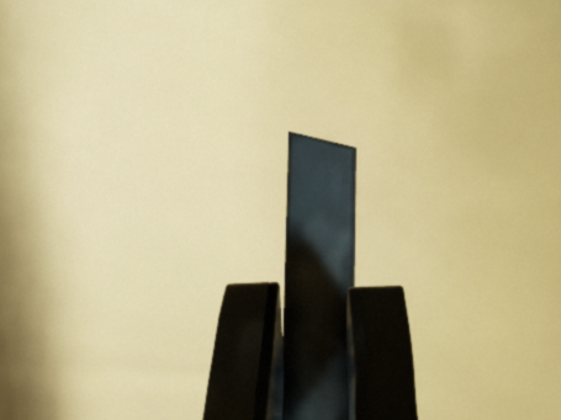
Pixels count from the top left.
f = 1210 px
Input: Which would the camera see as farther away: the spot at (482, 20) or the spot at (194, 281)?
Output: It's the spot at (194, 281).
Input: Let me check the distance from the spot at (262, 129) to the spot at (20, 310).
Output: I'd say 7.4 cm.
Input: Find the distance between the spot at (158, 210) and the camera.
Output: I'd say 25.2 cm.
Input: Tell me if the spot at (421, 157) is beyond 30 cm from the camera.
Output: no
